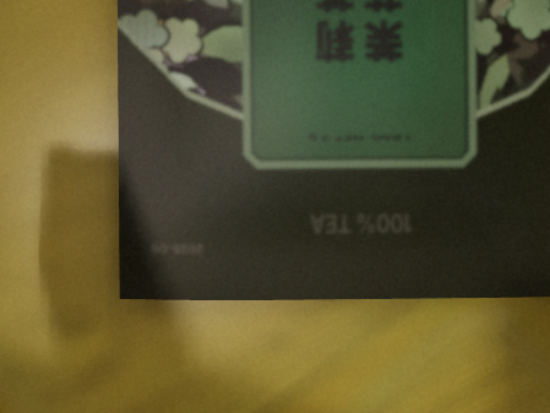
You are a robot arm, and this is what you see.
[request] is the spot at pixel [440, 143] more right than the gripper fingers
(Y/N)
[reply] Y
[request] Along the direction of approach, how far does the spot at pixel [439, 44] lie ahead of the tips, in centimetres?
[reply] about 2.3 centimetres
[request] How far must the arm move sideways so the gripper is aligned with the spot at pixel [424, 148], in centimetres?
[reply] right by 1.3 centimetres
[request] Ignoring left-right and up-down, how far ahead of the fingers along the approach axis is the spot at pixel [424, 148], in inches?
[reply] about 0.7 inches
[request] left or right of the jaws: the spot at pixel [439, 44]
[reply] right
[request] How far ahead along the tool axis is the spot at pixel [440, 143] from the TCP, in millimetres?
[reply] about 18 millimetres
